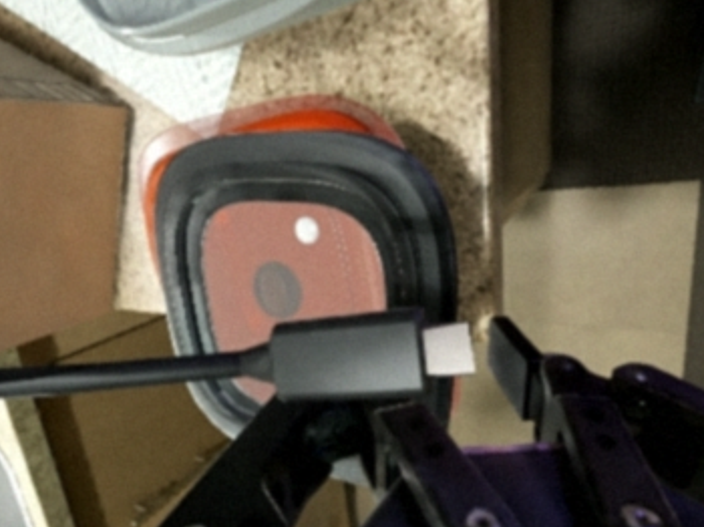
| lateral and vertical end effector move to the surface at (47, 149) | left by 21.7 cm, up by 6.8 cm |
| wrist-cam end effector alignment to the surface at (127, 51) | left by 17.9 cm, up by 13.0 cm |
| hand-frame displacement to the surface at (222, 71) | left by 10.7 cm, up by 11.3 cm, forward by 13.6 cm |
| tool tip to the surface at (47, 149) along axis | 13.1 cm |
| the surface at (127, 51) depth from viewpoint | 28.9 cm |
